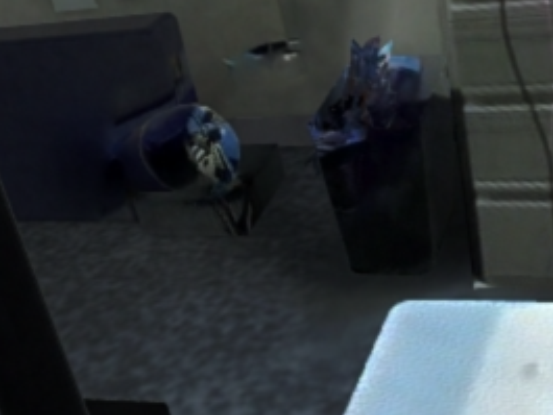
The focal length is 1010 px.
What depth would a depth sensor at the camera report for the surface at [447, 380] in metres? A rough figure will do. Just the number.
0.4
ok so the surface at [522, 26] and the surface at [472, 313], which one is further away from the camera in this shot
surface at [522, 26]
Range to the surface at [435, 413] in metres? A rough figure will do. Just the number.
0.4
Depth estimate for the surface at [481, 9], please. Use metres. A rough figure will do. Just the number.
1.5
Guess how far the surface at [531, 105] is from the lens. Use metres. A rough figure will do. Just the number.
1.6
Using depth, how far is the surface at [535, 263] from the surface at [522, 26] in metres? A rough figure will do. Just the number.
0.4
What depth does the camera see the surface at [535, 263] at in metres? A rough figure will do. Just the number.
1.7
Distance between the surface at [447, 380] and the surface at [481, 9] please
Use metres. A rough figure will do. Just the number.
1.2
